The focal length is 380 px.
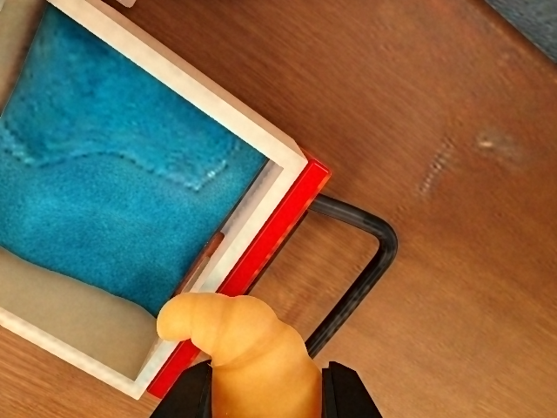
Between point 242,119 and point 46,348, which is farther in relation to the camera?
point 46,348

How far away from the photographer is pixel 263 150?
12.8cm

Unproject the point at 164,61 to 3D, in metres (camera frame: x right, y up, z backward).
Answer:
(-0.036, 0.046, -0.120)

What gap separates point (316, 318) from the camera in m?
0.24

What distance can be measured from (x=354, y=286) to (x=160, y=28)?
0.17 metres

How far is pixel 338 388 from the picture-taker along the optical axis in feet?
0.35

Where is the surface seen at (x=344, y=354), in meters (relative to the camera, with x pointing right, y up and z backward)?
(0.043, -0.095, -0.250)

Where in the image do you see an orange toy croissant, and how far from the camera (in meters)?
(273, 366), 0.108 meters

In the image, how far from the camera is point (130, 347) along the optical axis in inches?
6.48

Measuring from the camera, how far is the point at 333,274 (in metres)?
0.24

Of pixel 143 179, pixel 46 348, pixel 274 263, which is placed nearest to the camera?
pixel 46 348

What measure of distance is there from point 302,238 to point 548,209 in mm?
147

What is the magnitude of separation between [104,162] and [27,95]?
0.125 feet

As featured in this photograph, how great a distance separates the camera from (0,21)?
0.12 metres

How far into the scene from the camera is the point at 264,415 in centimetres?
10.4

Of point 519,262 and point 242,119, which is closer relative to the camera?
point 242,119

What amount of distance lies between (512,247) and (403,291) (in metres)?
0.07

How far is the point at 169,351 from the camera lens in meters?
0.15
